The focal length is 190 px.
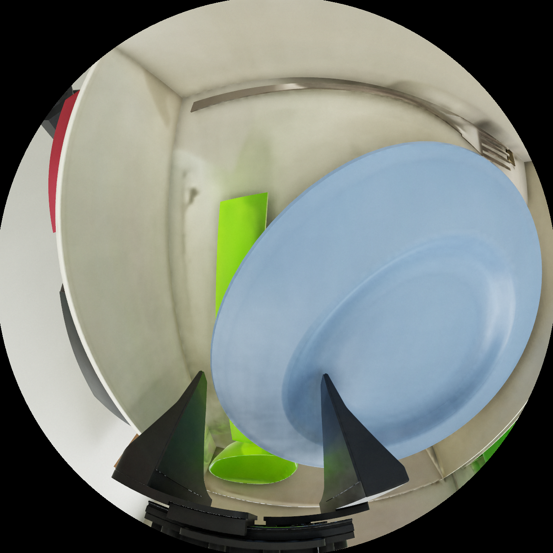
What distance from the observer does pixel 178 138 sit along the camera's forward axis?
92mm

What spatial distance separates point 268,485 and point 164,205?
312mm

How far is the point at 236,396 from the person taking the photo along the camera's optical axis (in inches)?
3.73

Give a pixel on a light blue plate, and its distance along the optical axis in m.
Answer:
(418,227), 0.060 m

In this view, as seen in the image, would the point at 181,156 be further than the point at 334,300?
Yes

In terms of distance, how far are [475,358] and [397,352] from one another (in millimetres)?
96

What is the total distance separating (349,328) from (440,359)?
0.090 metres

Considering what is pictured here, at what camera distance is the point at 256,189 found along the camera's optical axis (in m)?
0.097

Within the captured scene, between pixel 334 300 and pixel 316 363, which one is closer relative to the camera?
pixel 334 300

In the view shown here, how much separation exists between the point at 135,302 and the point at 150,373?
1.95 inches

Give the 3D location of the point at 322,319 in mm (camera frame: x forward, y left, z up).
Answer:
(80, -20, -18)

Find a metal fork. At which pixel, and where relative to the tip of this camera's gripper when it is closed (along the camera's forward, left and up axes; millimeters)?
(222,96), offset (-29, 24, 174)

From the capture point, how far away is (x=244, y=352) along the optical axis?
0.276 feet

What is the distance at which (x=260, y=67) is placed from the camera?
0.063m

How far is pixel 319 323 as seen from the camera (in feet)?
0.267

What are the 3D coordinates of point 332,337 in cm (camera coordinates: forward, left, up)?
(10.4, -3.2, -3.5)

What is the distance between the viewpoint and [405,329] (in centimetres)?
9.9

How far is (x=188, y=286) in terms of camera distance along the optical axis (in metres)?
0.120

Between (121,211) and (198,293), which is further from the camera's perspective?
(198,293)
